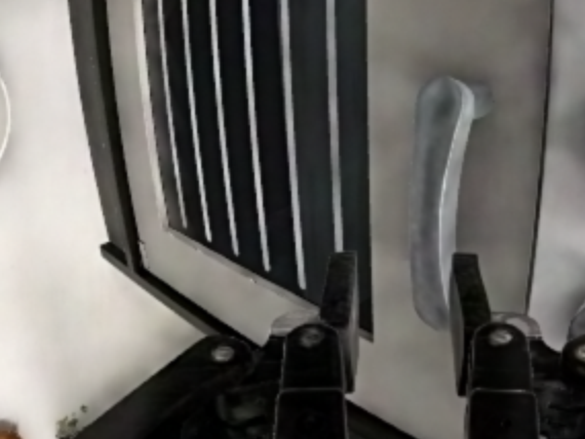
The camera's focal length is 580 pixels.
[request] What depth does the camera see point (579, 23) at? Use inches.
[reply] 6.0 in or so.
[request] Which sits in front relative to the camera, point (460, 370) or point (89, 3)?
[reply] It's point (460, 370).
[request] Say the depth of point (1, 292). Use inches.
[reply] 18.9 in or so.
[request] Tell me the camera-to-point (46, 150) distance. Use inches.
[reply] Maybe 18.8 in.
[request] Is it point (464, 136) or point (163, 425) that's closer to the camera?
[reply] Point (163, 425), it seems.
